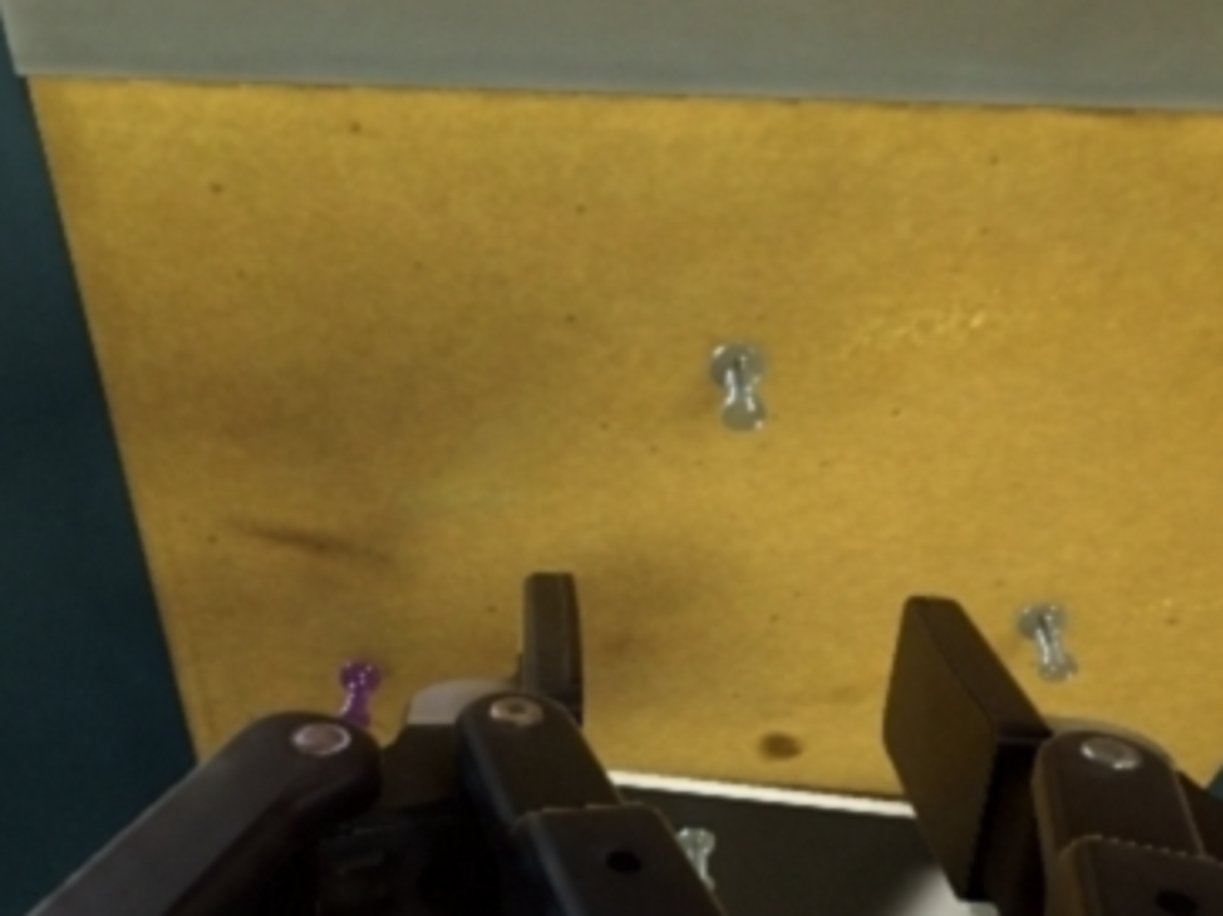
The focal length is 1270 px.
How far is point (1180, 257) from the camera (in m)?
0.186
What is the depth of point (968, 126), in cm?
17.4
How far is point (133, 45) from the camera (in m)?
0.171
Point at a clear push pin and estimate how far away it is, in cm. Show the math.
Pixel: (742, 362)
Edge pixels: (739, 340), (739, 430)
Apparent size = 430 - 340 = 90 px
True size ≈ 1.5 cm
Depth = focal length * true size / apparent size = 1270 * 1.5 / 90 = 21.2 cm
